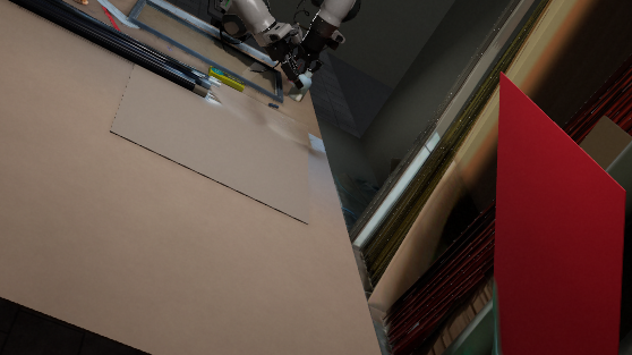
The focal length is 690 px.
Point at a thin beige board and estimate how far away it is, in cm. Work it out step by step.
Location: (198, 125)
Opposite edges: (125, 88), (307, 174)
Size in pixels = sqrt((307 - 125)^2 + (174 - 88)^2) = 201 px
True size ≈ 50.7 cm
Distance from the camera = focal length * true size / size in pixels = 690 * 50.7 / 201 = 174.0 cm
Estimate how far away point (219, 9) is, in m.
2.651
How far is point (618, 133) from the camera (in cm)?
218.9
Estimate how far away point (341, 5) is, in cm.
228.5
